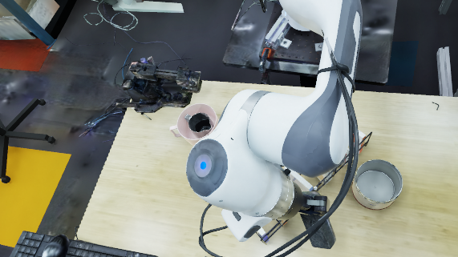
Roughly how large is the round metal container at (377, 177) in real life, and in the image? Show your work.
Physical size ≈ 13.6 cm
Edges: (360, 204), (392, 164)
Size in pixels = sqrt((392 - 360)^2 + (204 - 164)^2) = 51 px
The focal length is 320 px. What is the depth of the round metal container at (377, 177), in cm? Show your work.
Distance = focal length * physical size / size in pixels = 320 * 13.6 / 51 = 85.3 cm
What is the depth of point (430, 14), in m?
2.010
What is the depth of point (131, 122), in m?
1.106
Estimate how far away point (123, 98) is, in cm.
214.9
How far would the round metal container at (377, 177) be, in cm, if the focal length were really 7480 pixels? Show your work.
Distance = focal length * physical size / size in pixels = 7480 * 13.6 / 51 = 1994.7 cm
